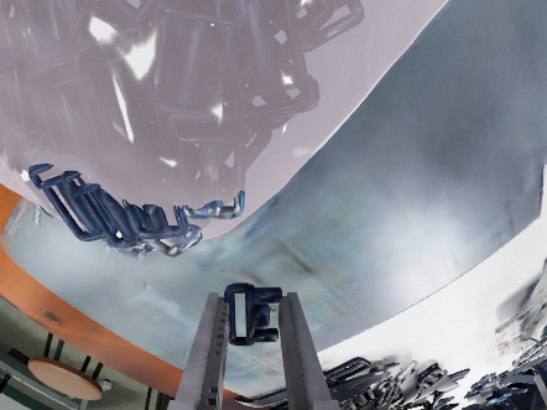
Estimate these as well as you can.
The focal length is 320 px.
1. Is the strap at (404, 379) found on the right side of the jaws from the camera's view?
yes
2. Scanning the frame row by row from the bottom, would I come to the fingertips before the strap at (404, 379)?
no
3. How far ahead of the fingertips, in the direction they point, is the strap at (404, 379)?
approx. 81 mm
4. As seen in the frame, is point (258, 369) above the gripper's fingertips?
no
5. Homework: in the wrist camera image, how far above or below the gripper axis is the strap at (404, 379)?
down: 141 mm
